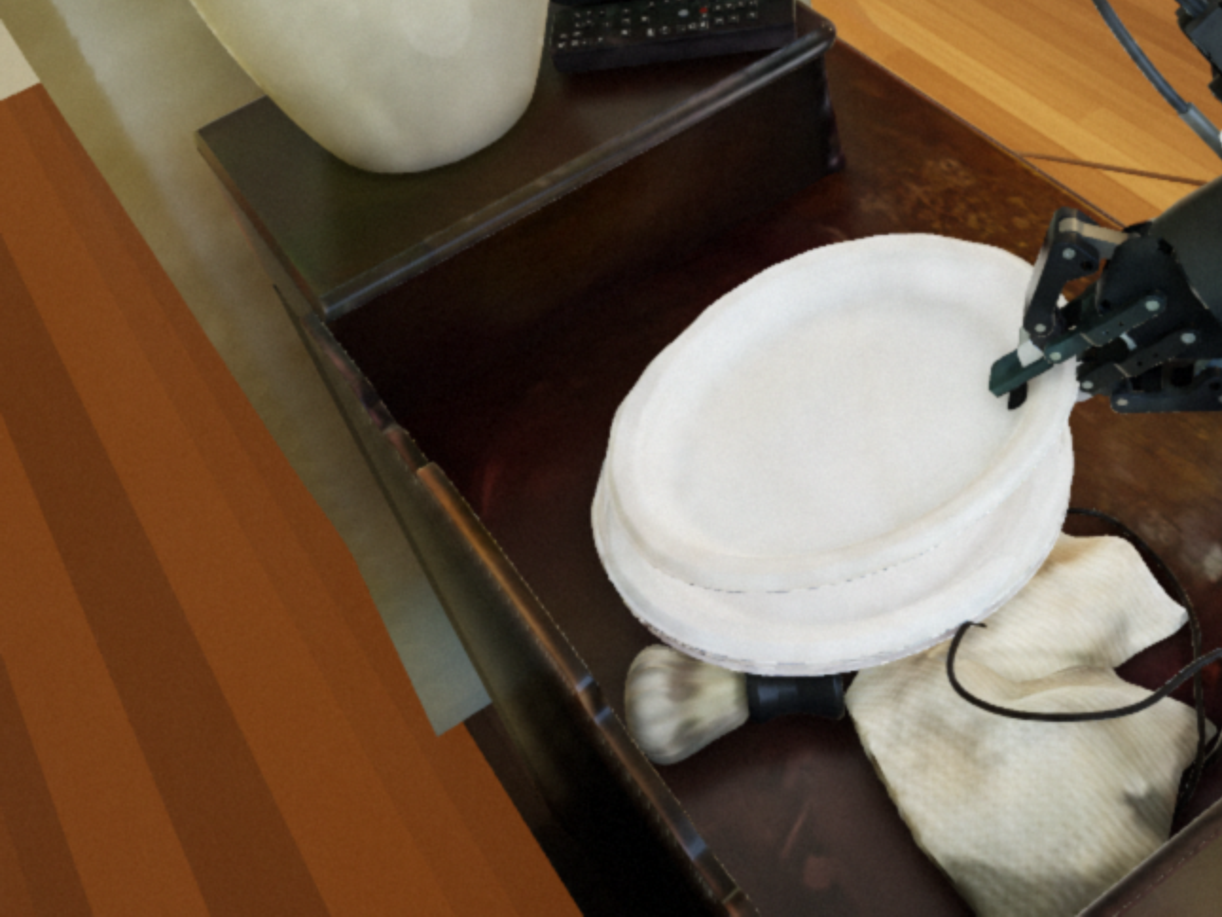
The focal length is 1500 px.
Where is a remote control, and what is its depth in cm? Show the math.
Pixel: (686, 25)
Edge pixels: (549, 44), (795, 11)
Size in the image = √((795 − 549)² + (44 − 11)²) = 248 px
Physical size ≈ 15.9 cm
Depth = focal length × physical size ÷ size in the image = 1500 × 15.9 ÷ 248 = 96.2 cm
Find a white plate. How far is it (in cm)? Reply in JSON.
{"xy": [825, 387], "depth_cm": 81.3}
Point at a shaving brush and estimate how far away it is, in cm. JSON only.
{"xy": [692, 692], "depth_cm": 73.5}
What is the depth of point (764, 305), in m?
0.868
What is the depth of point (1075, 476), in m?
0.833
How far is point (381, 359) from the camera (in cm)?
91.4
